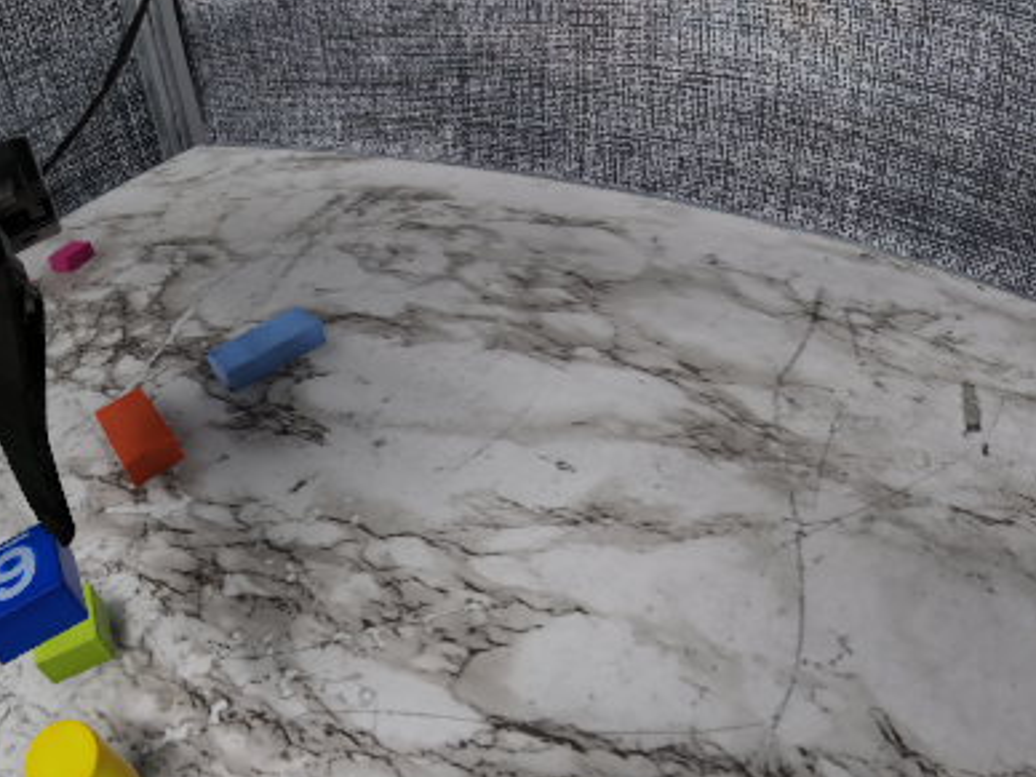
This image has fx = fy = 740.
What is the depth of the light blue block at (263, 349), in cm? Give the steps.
Actual span ≈ 6.3 cm
Endpoints: (216, 375), (319, 320)
Span in pixels = √((319 - 216)² + (375 - 320)²) = 117 px
Depth = focal length × actual span / span in pixels = 740 × 6.3 / 117 = 39.8 cm
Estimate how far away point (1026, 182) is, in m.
0.379
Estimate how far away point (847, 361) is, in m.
0.346
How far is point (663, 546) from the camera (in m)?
0.272
